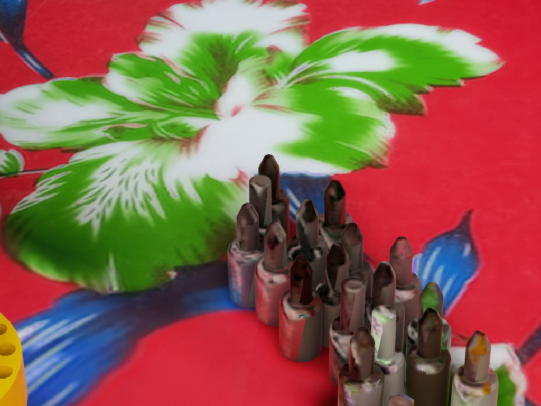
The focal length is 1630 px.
<question>From the camera, how far is the point at (373, 306)? Tell me briefly.</question>
<answer>41.8 cm, roughly.</answer>
<question>Check whether the distance from the camera to the point at (281, 324) exceeds 20 cm.</question>
<answer>Yes</answer>
<question>From the camera's point of view, is the point at (436, 318) more than 80 cm away?</question>
<answer>No</answer>
<question>How far off is the point at (280, 247) from whoever took this picture? Tell me briefly.</question>
<answer>Approximately 42.7 cm.</answer>
<question>distance the point at (280, 247) and the point at (436, 318)
Tell me briefly.</question>
<answer>It comes to 5.1 cm.</answer>
